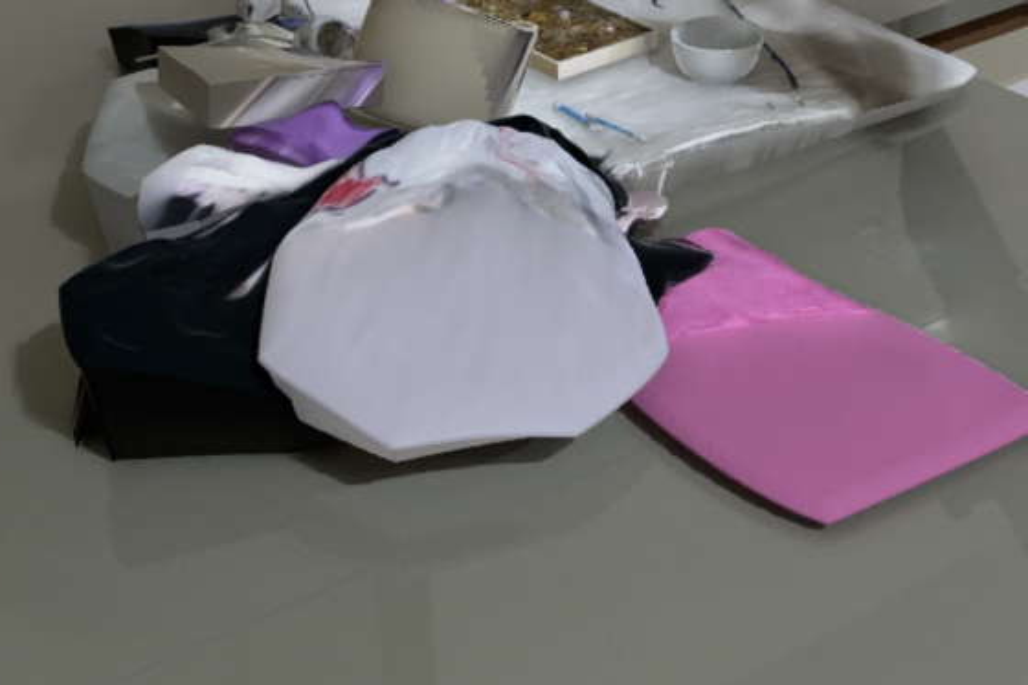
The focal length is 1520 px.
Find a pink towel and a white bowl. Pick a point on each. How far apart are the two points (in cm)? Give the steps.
Pink towel: pixel (830, 386), depth ≈ 102.3 cm
White bowl: pixel (689, 43), depth ≈ 145.7 cm
Offset across the image ≈ 32.5 cm
Depth offset = 145.7 − 102.3 = 43.4 cm
Distance = √(offset across the image² + depth offset²) = √(32.5² + 43.4²) = 54.2 cm
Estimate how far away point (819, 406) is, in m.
1.01
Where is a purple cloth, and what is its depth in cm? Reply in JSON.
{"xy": [329, 129], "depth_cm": 118.7}
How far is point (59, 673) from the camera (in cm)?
86.9
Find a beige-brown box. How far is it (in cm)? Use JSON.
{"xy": [235, 81], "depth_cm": 115.9}
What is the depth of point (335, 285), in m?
1.02
